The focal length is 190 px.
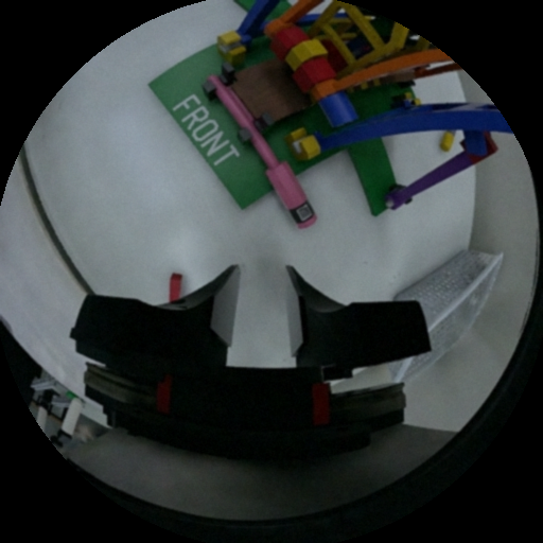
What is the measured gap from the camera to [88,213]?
13.2 centimetres

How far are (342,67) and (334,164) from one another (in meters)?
0.102

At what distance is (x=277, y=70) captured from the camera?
3.58 inches

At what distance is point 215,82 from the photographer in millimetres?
91

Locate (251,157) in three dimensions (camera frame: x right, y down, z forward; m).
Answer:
(-0.017, -0.098, 0.145)

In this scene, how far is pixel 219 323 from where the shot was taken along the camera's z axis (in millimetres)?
94

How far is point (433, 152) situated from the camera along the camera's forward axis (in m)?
0.172

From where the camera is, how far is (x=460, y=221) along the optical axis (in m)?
0.252

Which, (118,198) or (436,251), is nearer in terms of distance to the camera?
(118,198)

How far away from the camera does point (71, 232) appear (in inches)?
5.22

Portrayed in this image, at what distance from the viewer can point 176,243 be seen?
0.176 metres

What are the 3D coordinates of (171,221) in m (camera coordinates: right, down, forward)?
(-0.097, -0.049, 0.164)

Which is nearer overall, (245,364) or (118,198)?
(118,198)

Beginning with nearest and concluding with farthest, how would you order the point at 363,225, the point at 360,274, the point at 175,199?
the point at 175,199 < the point at 363,225 < the point at 360,274

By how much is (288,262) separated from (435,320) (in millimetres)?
213

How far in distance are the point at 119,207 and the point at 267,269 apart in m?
0.175

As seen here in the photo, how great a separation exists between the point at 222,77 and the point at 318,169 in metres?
0.124
